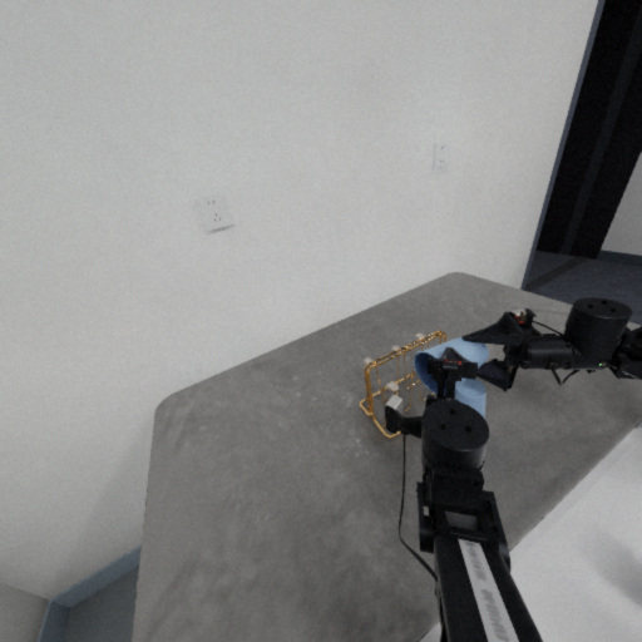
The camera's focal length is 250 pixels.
Q: distance between the gold cup rack seen at [438, 334] and the point at [460, 347]?
[a] 19.1 cm [b] 38.4 cm

a

Checking: how far is the gold cup rack seen at [438, 334] from my camera right now?
[a] 61.7 cm [b] 114.3 cm

a

What distance separates the point at [309, 117] from the camera?
[a] 29.9 cm [b] 46.5 cm [c] 72.3 cm [d] 112.5 cm

c

